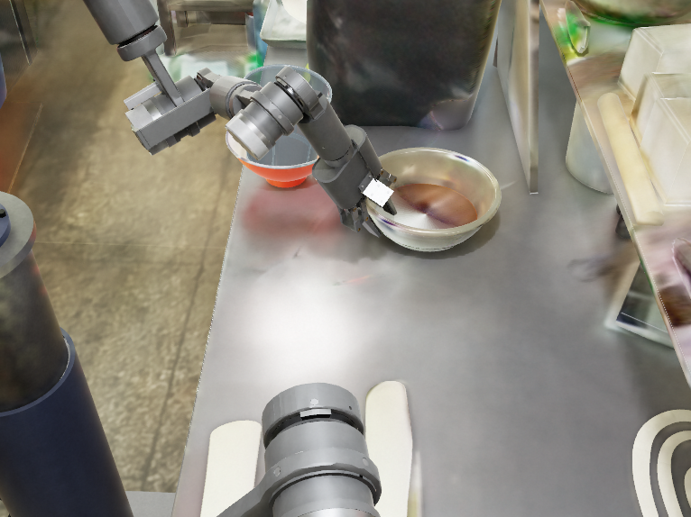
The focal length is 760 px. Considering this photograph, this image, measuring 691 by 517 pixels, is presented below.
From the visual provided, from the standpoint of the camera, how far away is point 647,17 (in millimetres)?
1159

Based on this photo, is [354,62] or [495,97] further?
[495,97]

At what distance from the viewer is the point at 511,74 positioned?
147.3 centimetres

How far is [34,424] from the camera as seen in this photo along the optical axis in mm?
1031

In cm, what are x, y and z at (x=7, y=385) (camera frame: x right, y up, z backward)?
(-43.7, -16.4, -97.9)

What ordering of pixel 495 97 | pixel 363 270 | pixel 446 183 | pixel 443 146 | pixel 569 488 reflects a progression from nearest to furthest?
pixel 569 488, pixel 363 270, pixel 446 183, pixel 443 146, pixel 495 97

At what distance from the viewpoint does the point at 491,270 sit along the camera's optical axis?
1.21 m

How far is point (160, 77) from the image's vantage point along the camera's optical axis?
109.3 centimetres

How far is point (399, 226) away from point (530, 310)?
237 millimetres

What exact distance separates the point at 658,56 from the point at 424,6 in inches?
18.68

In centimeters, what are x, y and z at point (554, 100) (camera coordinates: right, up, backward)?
(44.4, 33.6, -161.0)

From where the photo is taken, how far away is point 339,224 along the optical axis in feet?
4.25

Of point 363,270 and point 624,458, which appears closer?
point 624,458

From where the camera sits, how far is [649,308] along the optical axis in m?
1.12

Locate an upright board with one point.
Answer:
(520,19)

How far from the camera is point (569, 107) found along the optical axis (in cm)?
158.8

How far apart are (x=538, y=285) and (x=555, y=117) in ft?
1.68

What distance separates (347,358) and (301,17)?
100.9 centimetres
